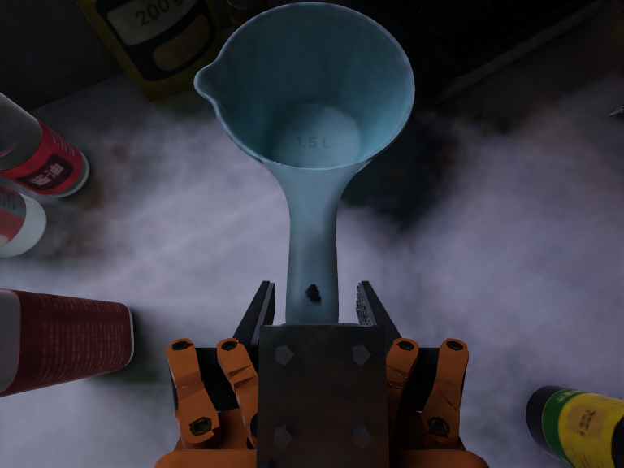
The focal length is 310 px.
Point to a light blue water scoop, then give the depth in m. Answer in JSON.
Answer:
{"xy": [292, 80], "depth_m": 0.354}

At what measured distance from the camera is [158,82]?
361mm

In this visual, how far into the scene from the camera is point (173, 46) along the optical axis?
33.3cm

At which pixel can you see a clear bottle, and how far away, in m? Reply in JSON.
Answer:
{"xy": [64, 164], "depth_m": 0.316}

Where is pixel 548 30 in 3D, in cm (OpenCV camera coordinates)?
(25.6, -22.0, 33.9)

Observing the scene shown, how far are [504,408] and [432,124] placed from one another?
0.991 feet

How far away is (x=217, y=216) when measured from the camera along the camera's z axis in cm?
34.0

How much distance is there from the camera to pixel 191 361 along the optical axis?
4.47 inches

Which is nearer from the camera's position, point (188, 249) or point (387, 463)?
point (387, 463)

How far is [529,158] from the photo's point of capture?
357 mm

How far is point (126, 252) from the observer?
1.081 ft

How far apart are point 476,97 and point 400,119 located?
0.577 ft

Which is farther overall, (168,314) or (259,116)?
(259,116)

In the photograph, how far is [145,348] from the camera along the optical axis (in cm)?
30.3

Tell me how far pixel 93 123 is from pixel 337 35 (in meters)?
0.299

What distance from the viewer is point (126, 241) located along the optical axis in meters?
0.333

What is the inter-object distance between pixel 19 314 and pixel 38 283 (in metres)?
0.168

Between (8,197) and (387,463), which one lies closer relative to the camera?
(387,463)

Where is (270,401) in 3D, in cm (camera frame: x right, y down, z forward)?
(-0.9, 3.5, 6.5)
